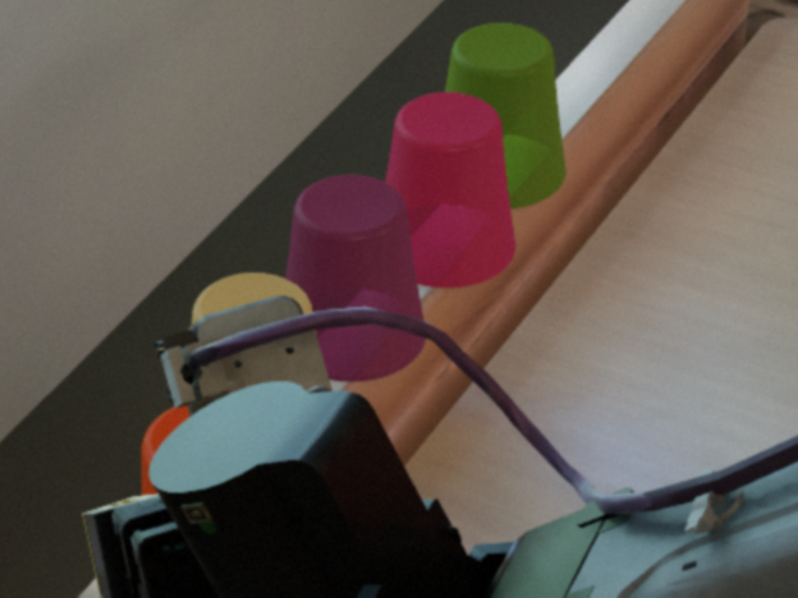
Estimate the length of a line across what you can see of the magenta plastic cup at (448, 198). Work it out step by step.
True size: about 10.5 cm
Opposite edges: (437, 92), (459, 287)
Size in pixels = sqrt((459 - 437)^2 + (287 - 92)^2) = 196 px
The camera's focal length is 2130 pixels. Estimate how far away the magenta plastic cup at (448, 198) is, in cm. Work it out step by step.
Distance = focal length * true size / size in pixels = 2130 * 10.5 / 196 = 114.1 cm
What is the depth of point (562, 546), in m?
0.652
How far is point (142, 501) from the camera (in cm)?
78.3
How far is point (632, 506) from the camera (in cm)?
61.7
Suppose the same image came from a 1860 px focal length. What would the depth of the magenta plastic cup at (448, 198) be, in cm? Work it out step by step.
Distance = focal length * true size / size in pixels = 1860 * 10.5 / 196 = 99.6 cm
